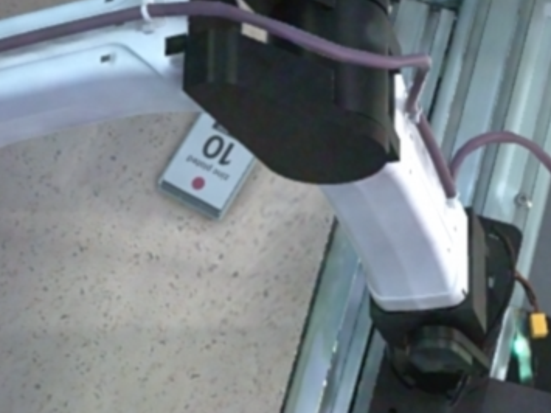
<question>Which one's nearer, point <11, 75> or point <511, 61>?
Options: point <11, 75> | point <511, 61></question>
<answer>point <11, 75></answer>
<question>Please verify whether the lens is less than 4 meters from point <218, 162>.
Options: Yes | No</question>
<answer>Yes</answer>
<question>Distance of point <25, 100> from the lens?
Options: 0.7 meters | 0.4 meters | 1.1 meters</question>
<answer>1.1 meters</answer>
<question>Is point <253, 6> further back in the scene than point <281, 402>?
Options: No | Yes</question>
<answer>No</answer>
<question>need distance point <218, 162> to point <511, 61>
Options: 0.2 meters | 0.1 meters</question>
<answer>0.2 meters</answer>
